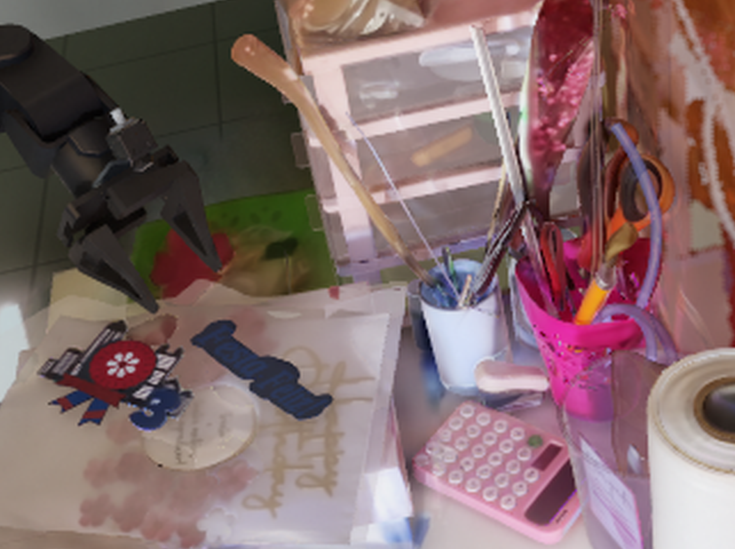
Q: Checking: how far is pixel (x=280, y=369) from my camera right now? Round it. Say it as you would aloud.
A: Ninety-six centimetres.
Q: What distance separates pixel (x=374, y=248) from the camera? Round it. Say it as you would aloud.
A: One hundred eleven centimetres.
Q: What distance is there between pixel (x=280, y=369) and pixel (x=534, y=435)? Round it. Say it as you would aloud.
A: Twenty-two centimetres.
Q: distance from camera to pixel (x=289, y=364)? Round it. Say it as you would aloud.
A: Ninety-six centimetres.
Q: Say which is more distant from the camera: pixel (x=534, y=435) or pixel (x=330, y=277).
A: Pixel (x=330, y=277).
Q: Give me the range from the camera to pixel (x=475, y=374). Round it. Say it as you would aloud.
A: One hundred six centimetres.
Q: Along the viewing direction, how far away is pixel (x=465, y=56)? Round it. Say it as you would aloud.
A: One hundred two centimetres.
Q: What distance is there between pixel (x=374, y=248) and pixel (x=475, y=374)? Round it. Say it as you would aloud.
A: Fourteen centimetres.
